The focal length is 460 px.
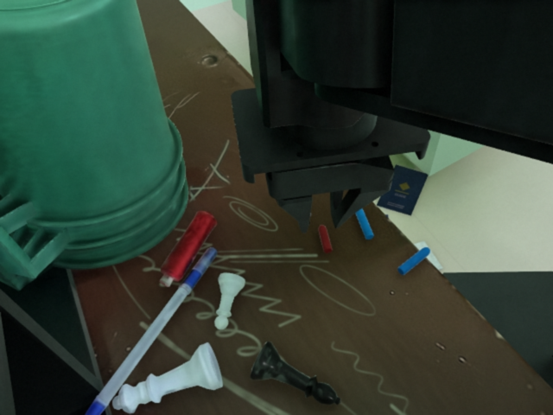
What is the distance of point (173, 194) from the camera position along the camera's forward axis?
36.1 cm

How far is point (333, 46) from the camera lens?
0.452 ft

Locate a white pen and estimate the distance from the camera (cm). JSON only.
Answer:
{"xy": [111, 386], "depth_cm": 27.7}

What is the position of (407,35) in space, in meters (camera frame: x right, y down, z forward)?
(0.033, -0.043, 0.115)

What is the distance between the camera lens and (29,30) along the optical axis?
0.227 m

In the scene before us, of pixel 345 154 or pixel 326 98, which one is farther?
pixel 345 154

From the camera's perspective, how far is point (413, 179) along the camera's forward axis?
5.874 ft

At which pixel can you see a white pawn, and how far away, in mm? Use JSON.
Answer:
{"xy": [228, 284], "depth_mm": 322}

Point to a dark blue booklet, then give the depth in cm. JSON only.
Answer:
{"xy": [400, 194], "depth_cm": 174.4}

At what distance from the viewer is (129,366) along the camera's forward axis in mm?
287

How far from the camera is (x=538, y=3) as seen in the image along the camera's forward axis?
8.9 centimetres

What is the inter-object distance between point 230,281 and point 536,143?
0.797 ft

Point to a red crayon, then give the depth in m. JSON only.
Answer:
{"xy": [326, 248], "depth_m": 0.348}

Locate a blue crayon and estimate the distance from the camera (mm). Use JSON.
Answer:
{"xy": [360, 217], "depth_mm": 365}

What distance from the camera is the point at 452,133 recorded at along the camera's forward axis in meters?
0.124

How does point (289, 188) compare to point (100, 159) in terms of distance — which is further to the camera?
point (100, 159)

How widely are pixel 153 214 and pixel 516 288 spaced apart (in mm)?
1129

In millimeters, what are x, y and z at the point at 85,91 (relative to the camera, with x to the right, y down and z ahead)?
(-107, -65, 259)

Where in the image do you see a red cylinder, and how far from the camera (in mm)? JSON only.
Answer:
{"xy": [202, 220], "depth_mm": 358}

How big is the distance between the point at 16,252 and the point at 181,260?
0.346 feet

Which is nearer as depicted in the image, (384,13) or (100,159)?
(384,13)

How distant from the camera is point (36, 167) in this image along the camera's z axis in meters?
0.280

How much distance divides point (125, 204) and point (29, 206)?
0.196ft
